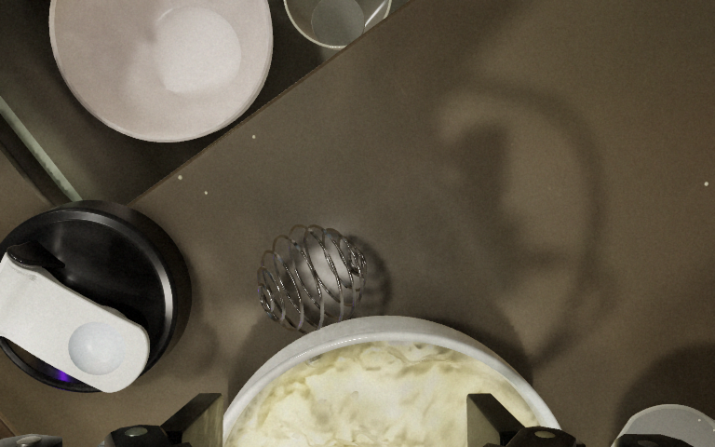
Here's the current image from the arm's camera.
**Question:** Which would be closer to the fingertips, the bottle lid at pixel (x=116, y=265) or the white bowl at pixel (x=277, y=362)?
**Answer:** The white bowl.

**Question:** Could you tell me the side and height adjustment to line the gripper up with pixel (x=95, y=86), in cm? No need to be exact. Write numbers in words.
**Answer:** Nineteen centimetres to the left, eighteen centimetres up.

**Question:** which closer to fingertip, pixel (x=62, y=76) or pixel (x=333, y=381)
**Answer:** Pixel (x=333, y=381).

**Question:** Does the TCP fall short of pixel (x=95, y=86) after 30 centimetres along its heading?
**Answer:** No.

